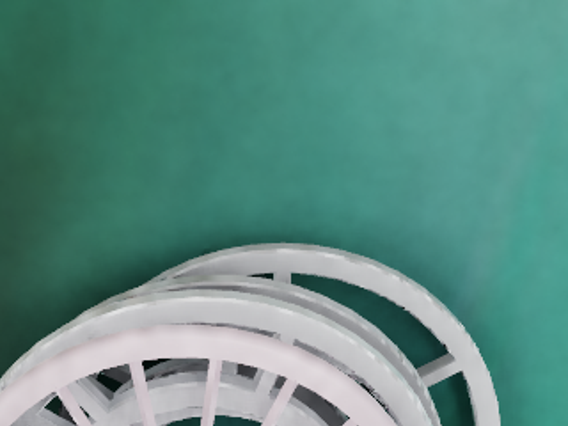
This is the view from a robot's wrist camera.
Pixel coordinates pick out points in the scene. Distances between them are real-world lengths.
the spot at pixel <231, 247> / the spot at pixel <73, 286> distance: 0.02m.
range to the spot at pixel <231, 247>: 0.13m.
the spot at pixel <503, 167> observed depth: 0.13m.
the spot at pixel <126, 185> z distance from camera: 0.13m.
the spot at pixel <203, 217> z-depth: 0.13m.
